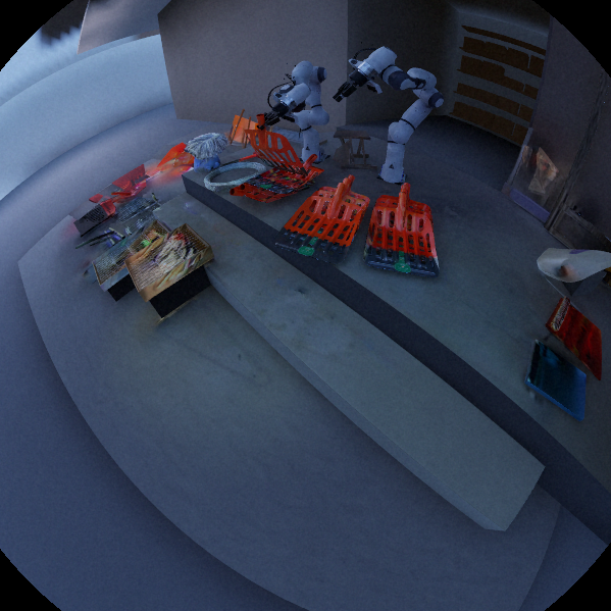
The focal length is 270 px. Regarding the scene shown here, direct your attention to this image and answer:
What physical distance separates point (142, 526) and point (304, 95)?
211.2cm

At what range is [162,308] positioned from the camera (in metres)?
1.271

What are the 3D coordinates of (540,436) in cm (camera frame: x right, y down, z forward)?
(84.3, 46.1, 60.4)

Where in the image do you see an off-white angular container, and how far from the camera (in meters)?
(580,277), 0.775 meters

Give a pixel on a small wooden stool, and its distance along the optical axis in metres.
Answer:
(342, 152), 1.590 metres

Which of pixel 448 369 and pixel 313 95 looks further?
pixel 313 95

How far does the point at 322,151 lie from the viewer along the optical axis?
1.745 meters

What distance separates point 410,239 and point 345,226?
0.313 metres

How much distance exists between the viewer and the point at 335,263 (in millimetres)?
1039

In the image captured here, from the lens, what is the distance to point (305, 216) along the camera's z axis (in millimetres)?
1241

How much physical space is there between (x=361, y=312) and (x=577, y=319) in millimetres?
1156

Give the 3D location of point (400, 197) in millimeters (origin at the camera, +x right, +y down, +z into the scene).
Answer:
(460, -525, 1163)

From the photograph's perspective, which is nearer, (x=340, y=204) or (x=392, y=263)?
(x=392, y=263)

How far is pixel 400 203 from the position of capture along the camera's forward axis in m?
1.160

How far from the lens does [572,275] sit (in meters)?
0.796

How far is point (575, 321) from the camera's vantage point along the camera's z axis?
0.819 meters

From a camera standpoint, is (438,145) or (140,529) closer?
(140,529)

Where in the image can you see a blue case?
(567, 379)

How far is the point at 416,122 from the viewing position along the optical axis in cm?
119.4

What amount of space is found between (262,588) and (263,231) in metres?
1.591
